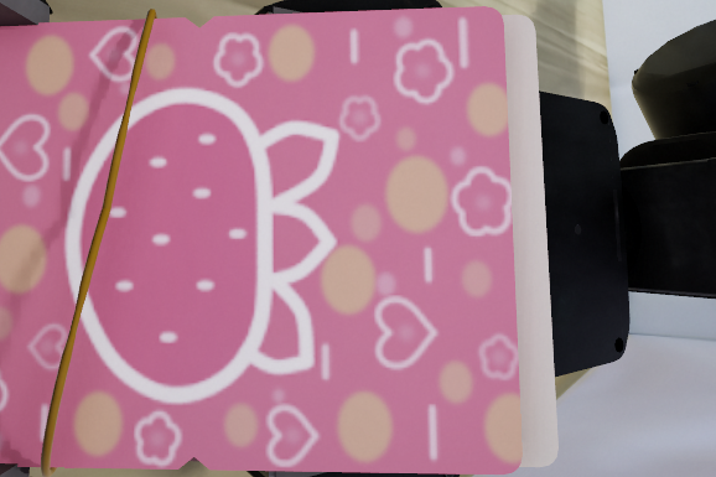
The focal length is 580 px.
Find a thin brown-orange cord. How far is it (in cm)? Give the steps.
Pixel: (52, 418)
Endpoints: (44, 476), (148, 11)
Span in pixels = √((148 - 44)² + (476 - 11)²) = 476 px
True span ≈ 9.8 cm
Distance = focal length · true span / span in pixels = 580 · 9.8 / 476 = 11.9 cm
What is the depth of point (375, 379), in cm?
12.2
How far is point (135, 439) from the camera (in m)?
0.124
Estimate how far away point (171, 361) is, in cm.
12.6
